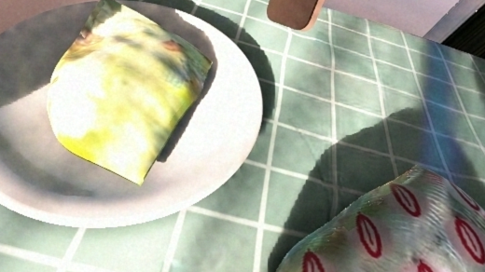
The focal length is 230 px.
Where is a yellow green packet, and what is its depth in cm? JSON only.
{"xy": [94, 88], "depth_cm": 13.1}
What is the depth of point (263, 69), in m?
0.206
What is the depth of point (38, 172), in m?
0.123
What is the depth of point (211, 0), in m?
0.243
